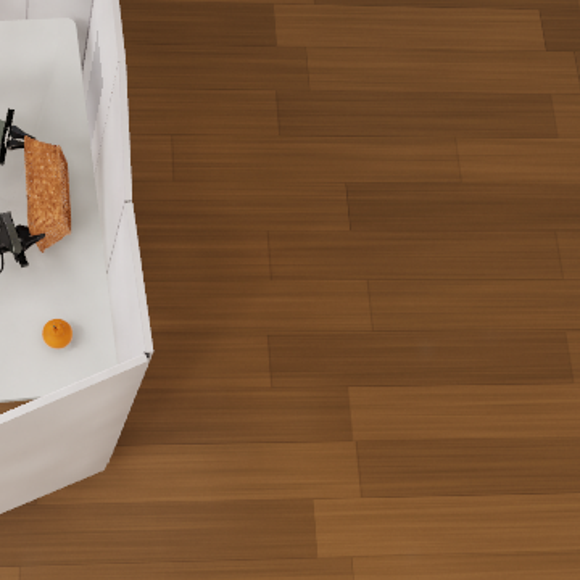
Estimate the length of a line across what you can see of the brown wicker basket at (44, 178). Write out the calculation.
Physical size ~ 28.5 cm
Edges: (45, 143), (50, 246)
Size in the image = sqrt((50 - 45)**2 + (246 - 143)**2) = 103 px
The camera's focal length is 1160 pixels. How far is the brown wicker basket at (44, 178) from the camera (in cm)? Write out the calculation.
Depth = focal length * physical size / size in the image = 1160 * 28.5 / 103 = 321.0 cm
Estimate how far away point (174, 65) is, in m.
4.409
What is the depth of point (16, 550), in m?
3.726
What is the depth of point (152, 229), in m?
4.163
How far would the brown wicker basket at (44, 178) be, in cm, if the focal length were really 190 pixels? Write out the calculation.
Depth = focal length * physical size / size in the image = 190 * 28.5 / 103 = 52.6 cm
